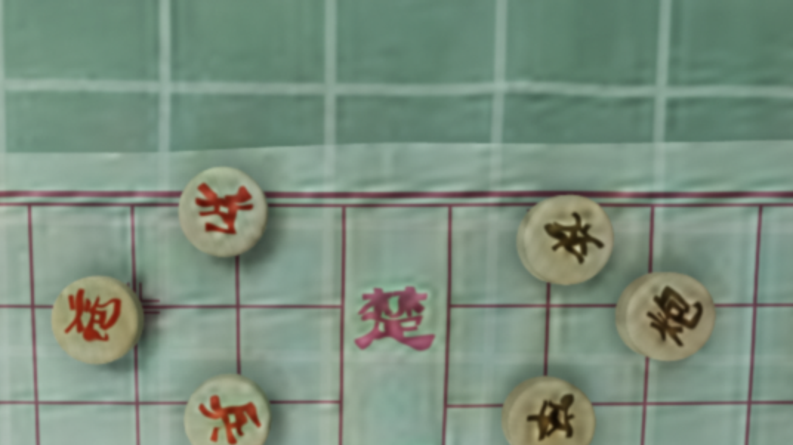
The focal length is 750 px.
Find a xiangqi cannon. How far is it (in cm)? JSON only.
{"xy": [96, 333], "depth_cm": 21.3}
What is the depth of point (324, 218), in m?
0.221
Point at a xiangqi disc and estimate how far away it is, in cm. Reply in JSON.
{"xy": [215, 210], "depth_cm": 20.9}
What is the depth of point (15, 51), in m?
0.218
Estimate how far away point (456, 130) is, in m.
0.219
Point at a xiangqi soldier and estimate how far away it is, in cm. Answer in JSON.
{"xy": [227, 404], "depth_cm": 21.4}
